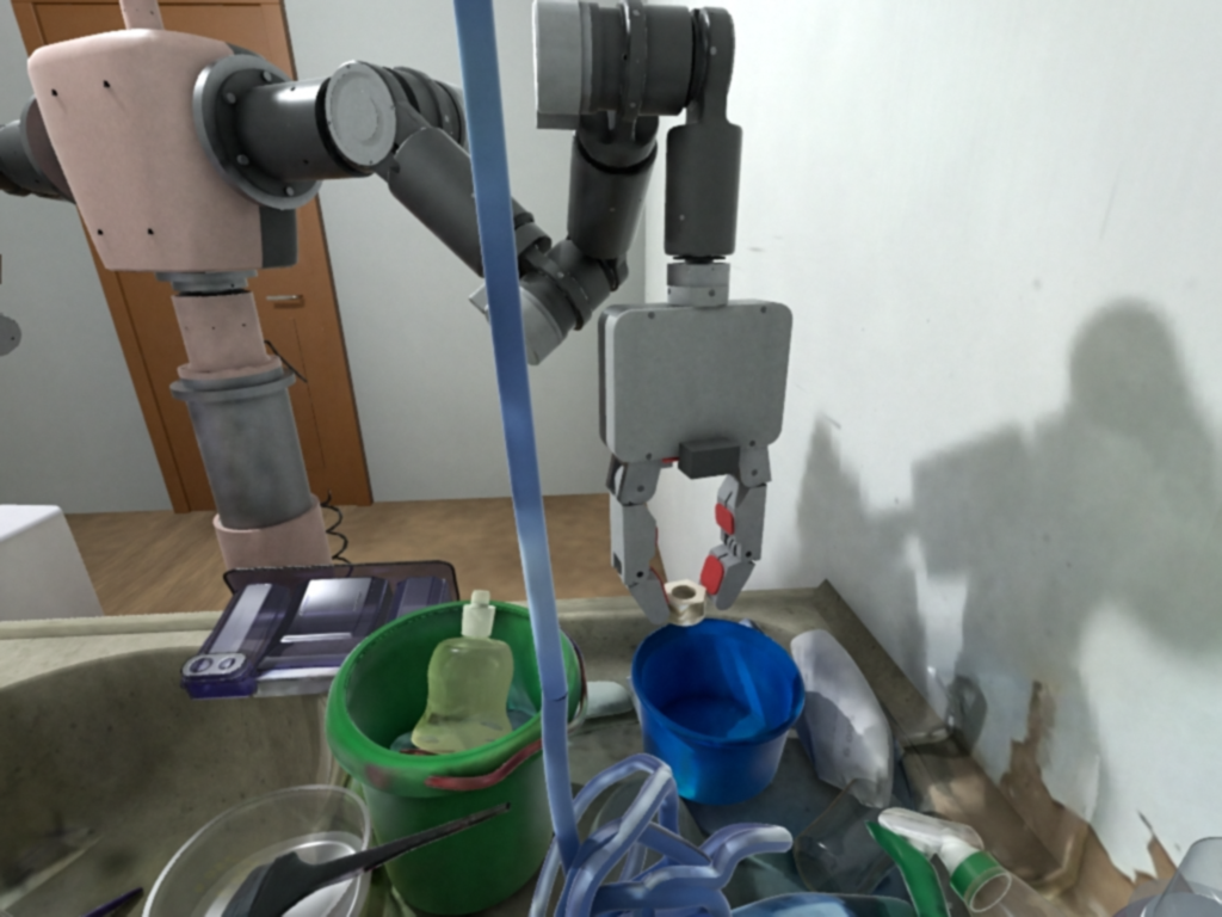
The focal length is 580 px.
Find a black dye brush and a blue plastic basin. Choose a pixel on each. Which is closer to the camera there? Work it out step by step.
Black dye brush: at (257, 892), depth ≈ 41.9 cm
Blue plastic basin: at (730, 679), depth ≈ 64.7 cm
Depths: 41.9 < 64.7
Closer to the camera: black dye brush
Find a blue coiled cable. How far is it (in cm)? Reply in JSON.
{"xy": [699, 877], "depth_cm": 14.7}
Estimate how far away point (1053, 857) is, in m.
0.431
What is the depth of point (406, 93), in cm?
59.3
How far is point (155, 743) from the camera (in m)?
0.706
